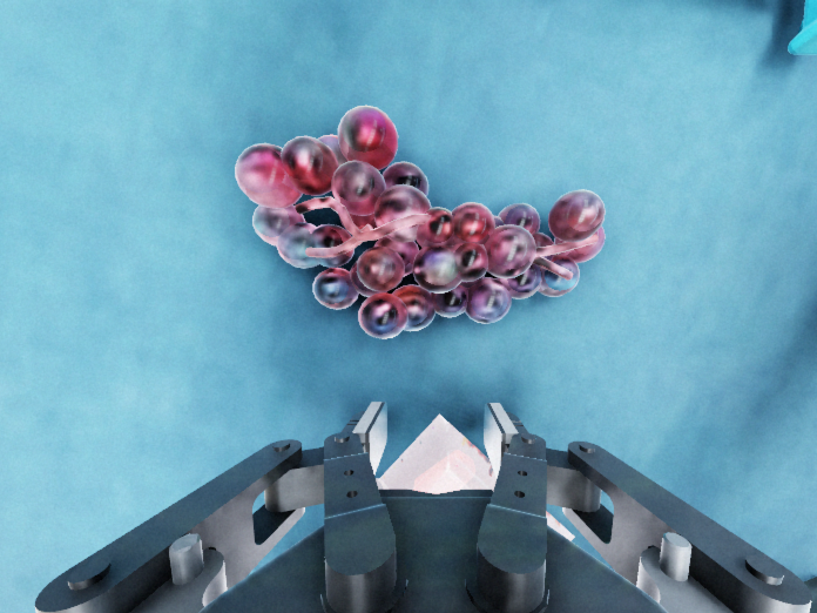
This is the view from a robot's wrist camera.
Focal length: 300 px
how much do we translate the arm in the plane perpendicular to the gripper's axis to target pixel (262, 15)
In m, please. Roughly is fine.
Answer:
0.08 to the left; 0.18 up
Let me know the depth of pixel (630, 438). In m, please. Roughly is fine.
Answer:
0.17
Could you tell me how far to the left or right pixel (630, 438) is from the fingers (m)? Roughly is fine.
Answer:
0.11 to the right
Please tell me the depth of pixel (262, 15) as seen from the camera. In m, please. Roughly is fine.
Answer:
0.13
